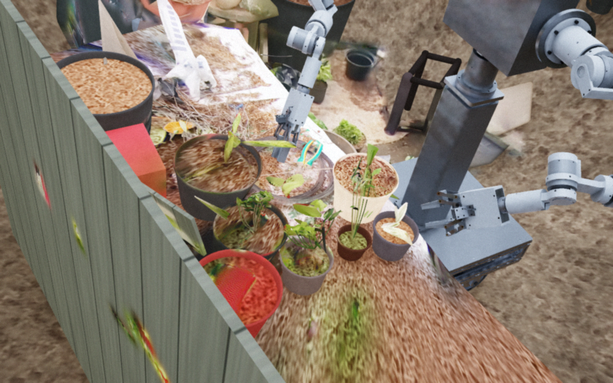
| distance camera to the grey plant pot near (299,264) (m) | 1.62 |
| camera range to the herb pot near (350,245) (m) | 1.73 |
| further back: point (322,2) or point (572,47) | point (322,2) |
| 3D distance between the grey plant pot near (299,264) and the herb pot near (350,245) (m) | 0.18 |
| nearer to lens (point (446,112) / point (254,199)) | point (254,199) |
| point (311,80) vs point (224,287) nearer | point (224,287) |
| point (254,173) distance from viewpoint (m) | 1.75 |
